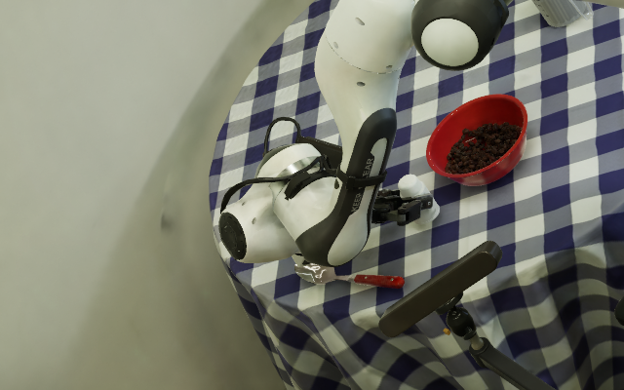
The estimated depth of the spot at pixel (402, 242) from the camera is 9.9 ft.
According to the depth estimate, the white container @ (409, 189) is 9.7 ft from the camera.
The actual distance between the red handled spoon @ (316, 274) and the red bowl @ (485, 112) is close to 1.1 ft.
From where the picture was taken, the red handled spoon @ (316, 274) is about 10.0 ft away.
